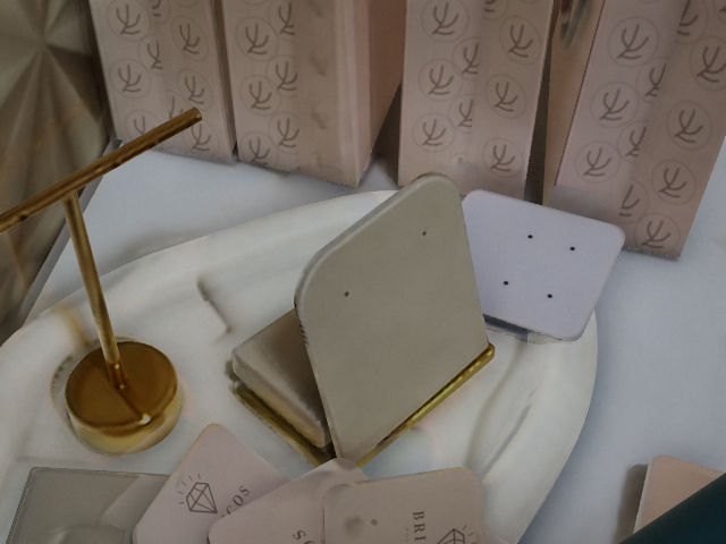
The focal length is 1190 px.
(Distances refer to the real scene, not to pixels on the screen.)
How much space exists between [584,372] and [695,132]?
0.081 meters

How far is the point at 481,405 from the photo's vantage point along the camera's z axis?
35.9cm

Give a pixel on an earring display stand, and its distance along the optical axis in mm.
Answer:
(377, 340), 324 mm

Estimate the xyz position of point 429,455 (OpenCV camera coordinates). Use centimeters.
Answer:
(1.9, 5.4, 34.7)

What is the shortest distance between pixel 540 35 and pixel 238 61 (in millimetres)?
105

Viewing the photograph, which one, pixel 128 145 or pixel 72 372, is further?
pixel 72 372

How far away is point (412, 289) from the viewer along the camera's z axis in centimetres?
32.7

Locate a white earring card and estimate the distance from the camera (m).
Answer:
(523, 278), 0.377 m

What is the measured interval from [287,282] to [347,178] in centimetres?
5.2

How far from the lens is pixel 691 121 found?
361 mm

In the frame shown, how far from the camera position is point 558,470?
34.0 cm

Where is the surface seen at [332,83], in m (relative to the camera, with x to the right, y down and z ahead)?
(-0.010, -0.062, 0.391)

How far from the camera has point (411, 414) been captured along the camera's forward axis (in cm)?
34.7

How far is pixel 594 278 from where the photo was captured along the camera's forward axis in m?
0.376

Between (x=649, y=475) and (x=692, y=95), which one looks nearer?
(x=649, y=475)

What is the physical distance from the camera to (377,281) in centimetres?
31.5

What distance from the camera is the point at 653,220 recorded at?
1.294 feet

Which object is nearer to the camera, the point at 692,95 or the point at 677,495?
the point at 677,495

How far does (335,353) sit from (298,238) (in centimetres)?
9.1
